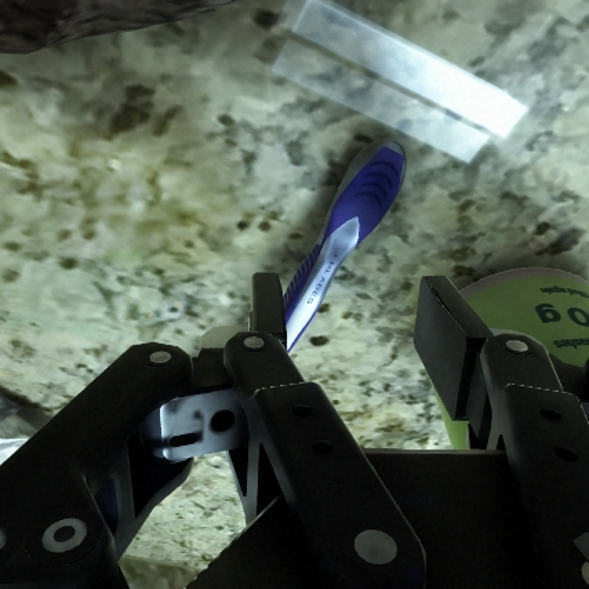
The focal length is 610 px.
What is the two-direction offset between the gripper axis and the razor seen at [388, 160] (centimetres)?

1.4 cm right, 3.4 cm up.

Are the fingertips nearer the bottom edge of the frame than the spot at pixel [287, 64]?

Yes.

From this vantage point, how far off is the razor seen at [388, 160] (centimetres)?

18.0 cm.

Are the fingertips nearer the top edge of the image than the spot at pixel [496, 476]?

Yes.

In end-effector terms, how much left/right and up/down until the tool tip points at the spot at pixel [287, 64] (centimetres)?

1.6 cm left, 6.1 cm up.

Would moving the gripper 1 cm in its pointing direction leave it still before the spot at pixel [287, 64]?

Yes.

